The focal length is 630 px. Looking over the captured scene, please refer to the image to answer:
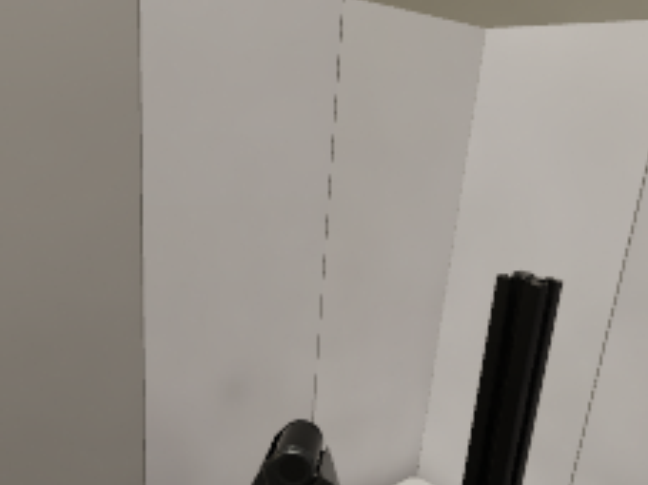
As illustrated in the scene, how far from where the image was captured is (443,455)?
157.1cm

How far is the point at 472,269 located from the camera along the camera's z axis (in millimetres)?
1495

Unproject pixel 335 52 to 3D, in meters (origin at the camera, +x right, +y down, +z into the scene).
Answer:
(0.022, -0.345, 1.234)

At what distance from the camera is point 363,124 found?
1306mm

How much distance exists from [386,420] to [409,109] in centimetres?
73.2

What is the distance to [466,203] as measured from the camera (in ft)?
4.927

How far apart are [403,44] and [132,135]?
0.604 metres

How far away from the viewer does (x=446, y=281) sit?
5.078 feet

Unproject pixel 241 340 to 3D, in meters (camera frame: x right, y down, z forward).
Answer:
(-0.160, 0.195, 1.207)

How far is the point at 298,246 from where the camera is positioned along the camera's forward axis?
1259 millimetres

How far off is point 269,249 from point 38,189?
0.426m

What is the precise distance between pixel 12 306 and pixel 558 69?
1.112 m

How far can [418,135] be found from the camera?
1397 mm

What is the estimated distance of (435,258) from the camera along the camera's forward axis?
1.506 metres

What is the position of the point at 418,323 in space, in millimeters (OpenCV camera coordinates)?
(230, 203, 1517)

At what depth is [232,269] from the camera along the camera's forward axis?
45.87 inches
